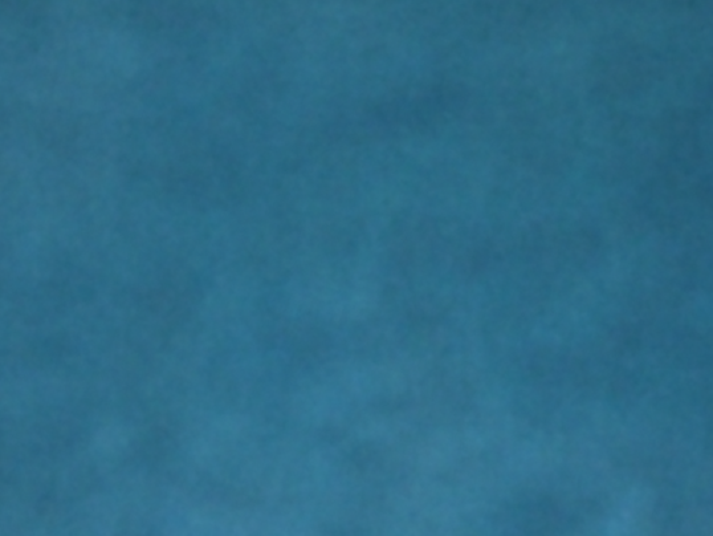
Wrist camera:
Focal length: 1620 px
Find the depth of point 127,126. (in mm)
216 millimeters
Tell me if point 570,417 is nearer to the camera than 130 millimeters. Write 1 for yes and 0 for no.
0
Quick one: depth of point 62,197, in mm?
217 millimeters
